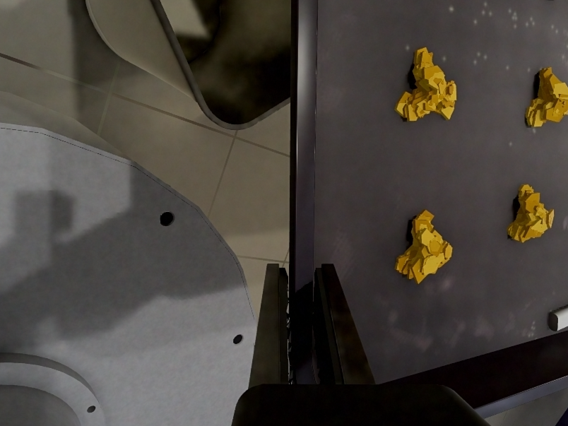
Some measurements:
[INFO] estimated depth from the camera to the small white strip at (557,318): 21.7 cm
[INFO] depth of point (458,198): 18.0 cm
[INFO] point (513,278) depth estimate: 20.4 cm
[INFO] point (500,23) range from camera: 17.4 cm
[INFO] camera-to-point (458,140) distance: 17.5 cm
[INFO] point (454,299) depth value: 18.9 cm
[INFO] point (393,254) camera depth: 17.0 cm
